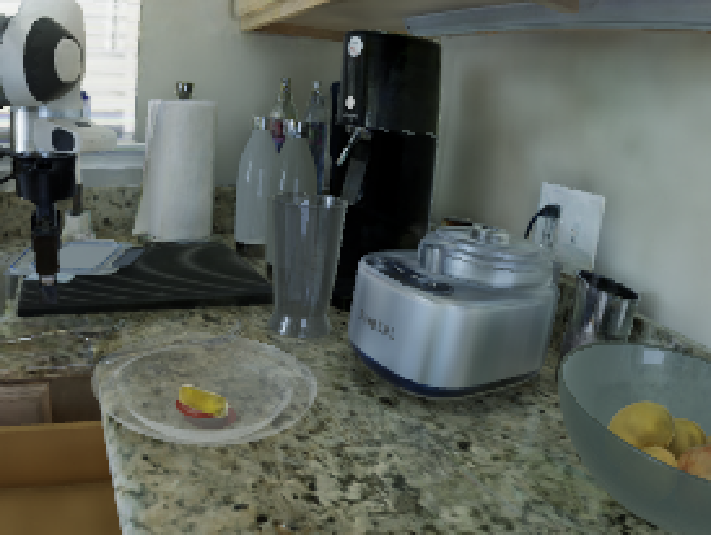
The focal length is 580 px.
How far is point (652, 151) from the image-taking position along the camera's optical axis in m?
0.70

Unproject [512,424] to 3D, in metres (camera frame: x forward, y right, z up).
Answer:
(0.608, 0.177, -0.168)

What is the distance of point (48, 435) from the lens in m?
0.59

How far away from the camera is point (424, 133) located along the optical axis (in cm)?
85.8

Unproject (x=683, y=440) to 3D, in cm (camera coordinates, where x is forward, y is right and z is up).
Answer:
(49.5, 33.2, -16.0)

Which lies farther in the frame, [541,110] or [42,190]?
[541,110]

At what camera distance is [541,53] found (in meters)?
0.86

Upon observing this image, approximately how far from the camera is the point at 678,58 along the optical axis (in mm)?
645

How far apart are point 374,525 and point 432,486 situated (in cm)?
8.0

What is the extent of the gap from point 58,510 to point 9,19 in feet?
1.80

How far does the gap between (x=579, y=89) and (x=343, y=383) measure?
552mm

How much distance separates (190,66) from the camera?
1.19 metres

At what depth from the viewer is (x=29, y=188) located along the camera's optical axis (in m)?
0.56

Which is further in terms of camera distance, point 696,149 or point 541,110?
point 541,110

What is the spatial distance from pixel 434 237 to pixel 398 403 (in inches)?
8.46

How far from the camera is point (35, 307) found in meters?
0.71
